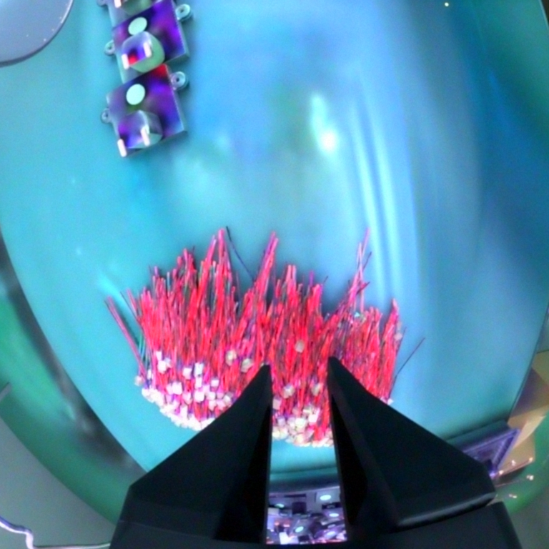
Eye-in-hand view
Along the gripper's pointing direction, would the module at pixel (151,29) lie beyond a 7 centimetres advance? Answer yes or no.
no

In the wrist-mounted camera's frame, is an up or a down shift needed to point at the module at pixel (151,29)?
up

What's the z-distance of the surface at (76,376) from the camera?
18.0 centimetres

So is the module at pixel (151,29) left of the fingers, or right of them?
left

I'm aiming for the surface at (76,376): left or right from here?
left

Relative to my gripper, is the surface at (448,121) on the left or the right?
right

